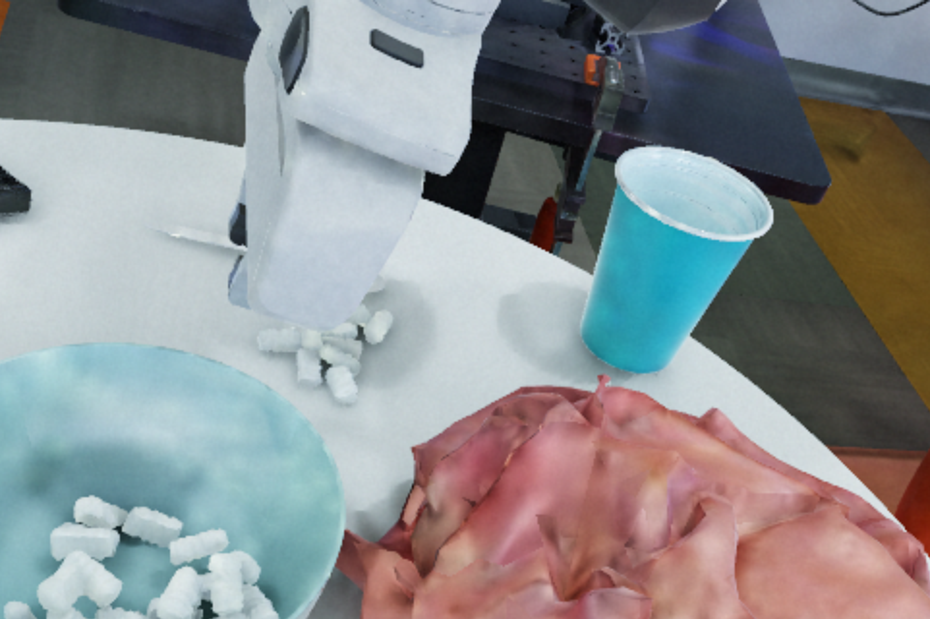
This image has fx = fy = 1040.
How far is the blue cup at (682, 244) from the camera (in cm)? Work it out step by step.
Real size: about 13.4 cm
Edges: (654, 373), (702, 156)
Size in pixels = sqrt((702 - 654)^2 + (373 - 156)^2) = 222 px
Depth = focal length * real size / size in pixels = 1040 * 13.4 / 222 = 62.8 cm
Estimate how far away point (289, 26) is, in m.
0.37
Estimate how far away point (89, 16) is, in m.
0.74
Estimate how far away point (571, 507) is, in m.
0.44
